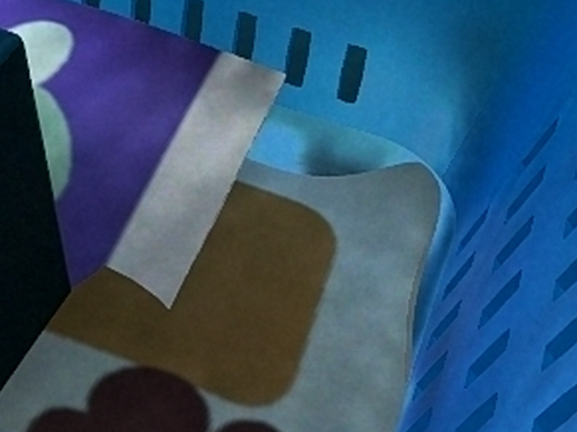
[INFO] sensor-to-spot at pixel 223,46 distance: 15.5 cm
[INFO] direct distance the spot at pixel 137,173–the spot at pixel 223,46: 2.7 cm
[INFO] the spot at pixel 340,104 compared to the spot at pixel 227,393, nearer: The spot at pixel 227,393
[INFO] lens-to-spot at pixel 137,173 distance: 13.7 cm
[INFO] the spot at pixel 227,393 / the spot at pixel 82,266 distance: 2.3 cm
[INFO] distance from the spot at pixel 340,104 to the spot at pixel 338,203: 1.7 cm
